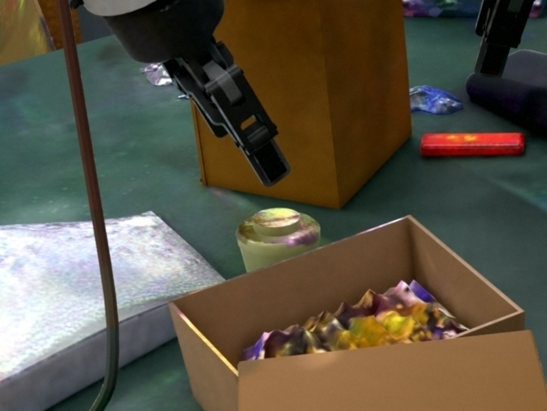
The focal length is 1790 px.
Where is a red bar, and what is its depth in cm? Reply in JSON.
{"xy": [465, 145], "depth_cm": 142.8}
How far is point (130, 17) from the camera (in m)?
1.145
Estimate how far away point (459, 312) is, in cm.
119.3
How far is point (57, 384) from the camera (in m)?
1.192
